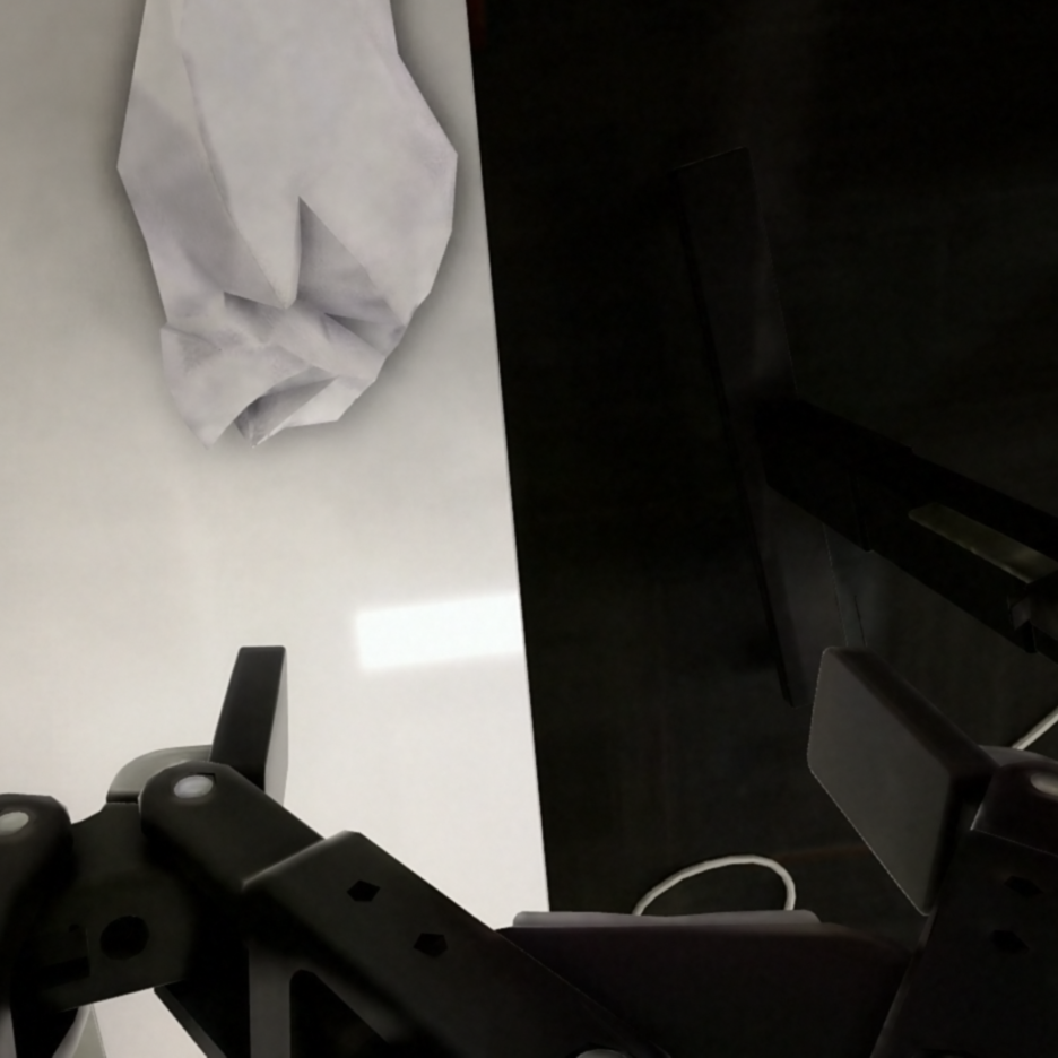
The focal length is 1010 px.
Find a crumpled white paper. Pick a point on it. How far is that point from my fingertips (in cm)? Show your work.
Where the fingertips would meet: pixel (539, 665), depth ≈ 17.2 cm
Crumpled white paper: pixel (267, 321), depth ≈ 20.3 cm
Ahead = object depth - fingertip depth = 20.3 - 17.2 = 3.1 cm
Right of the fingertips ≈ -5.0 cm
Down from the fingertips ≈ -6.4 cm
Straight-line distance = √(ahead² + right² + down²) = √(3.1² + (-5.0)² + (-6.4)²) = 8.7 cm
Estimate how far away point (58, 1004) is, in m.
0.108
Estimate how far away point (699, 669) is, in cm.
121.6
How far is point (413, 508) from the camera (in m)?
0.246
